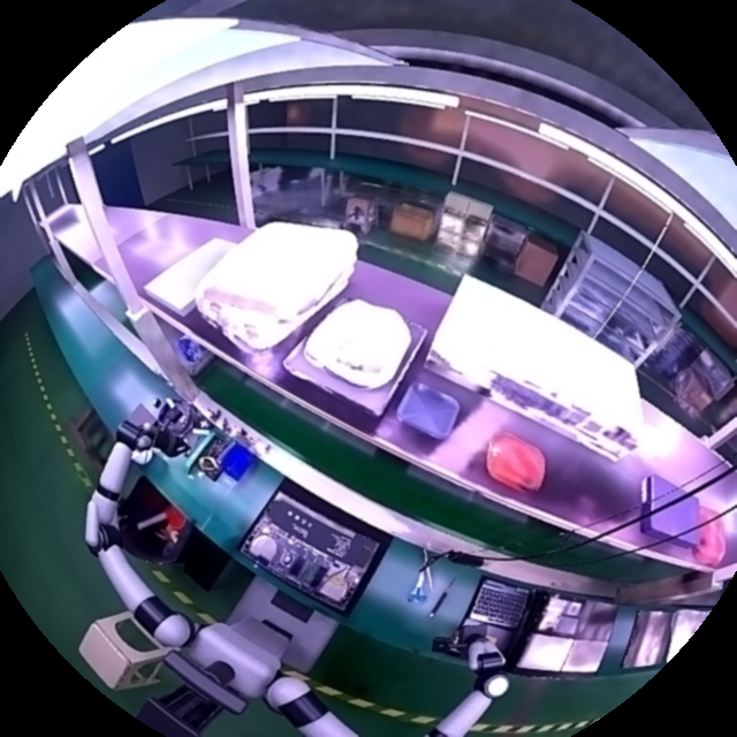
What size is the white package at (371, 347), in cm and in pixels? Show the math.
Real size ~ 16.6 cm
Edge pixels: (321, 323), (400, 362)
Size in pixels = sqrt((400 - 321)**2 + (362 - 323)**2) = 88 px
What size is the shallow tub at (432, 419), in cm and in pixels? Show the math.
Real size ~ 9.9 cm
Edge pixels: (402, 399), (454, 423)
Size in pixels = sqrt((454 - 402)**2 + (423 - 399)**2) = 57 px
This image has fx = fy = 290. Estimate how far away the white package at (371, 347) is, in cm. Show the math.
Depth = focal length * real size / size in pixels = 290 * 16.6 / 88 = 54.7 cm
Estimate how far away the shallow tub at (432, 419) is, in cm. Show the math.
Depth = focal length * real size / size in pixels = 290 * 9.9 / 57 = 50.4 cm
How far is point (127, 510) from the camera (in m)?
0.93
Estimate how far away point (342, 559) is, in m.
0.72
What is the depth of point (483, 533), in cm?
82.5
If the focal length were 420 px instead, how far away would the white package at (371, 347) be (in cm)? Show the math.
Depth = focal length * real size / size in pixels = 420 * 16.6 / 88 = 79.2 cm
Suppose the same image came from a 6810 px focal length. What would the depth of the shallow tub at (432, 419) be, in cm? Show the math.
Depth = focal length * real size / size in pixels = 6810 * 9.9 / 57 = 1182.8 cm
